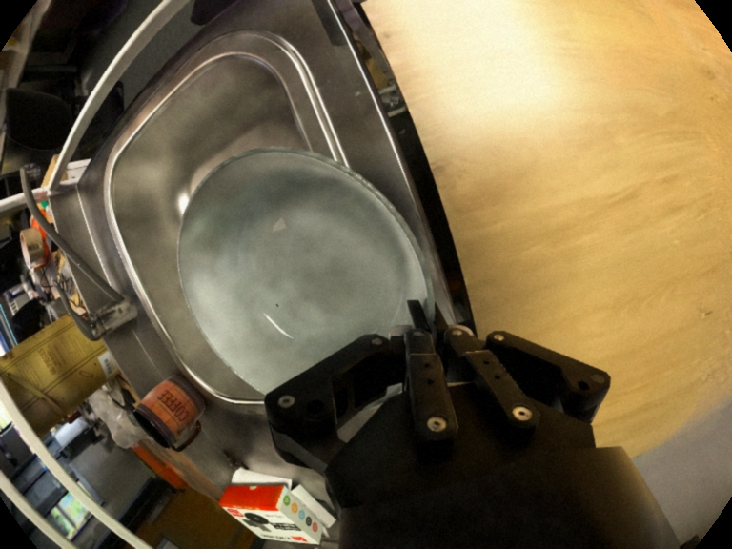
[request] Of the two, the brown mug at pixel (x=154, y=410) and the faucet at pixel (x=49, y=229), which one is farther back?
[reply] The brown mug sits farther back.
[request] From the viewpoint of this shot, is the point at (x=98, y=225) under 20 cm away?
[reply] no
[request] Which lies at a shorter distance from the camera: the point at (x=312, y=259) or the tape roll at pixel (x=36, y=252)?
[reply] The point at (x=312, y=259) is nearer.
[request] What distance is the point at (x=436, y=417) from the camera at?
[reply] 7.0 cm from the camera.
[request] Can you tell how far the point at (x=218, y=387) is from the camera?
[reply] It's roughly 41.5 cm from the lens.
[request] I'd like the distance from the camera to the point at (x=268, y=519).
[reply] Roughly 41.8 cm from the viewpoint.
